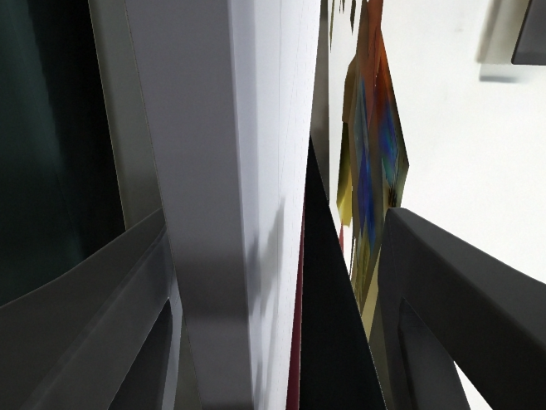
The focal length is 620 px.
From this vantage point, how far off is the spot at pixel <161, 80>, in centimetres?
5.0 cm
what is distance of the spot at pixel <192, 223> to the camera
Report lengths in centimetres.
6.2 cm
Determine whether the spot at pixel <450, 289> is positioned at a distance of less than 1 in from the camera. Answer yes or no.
No
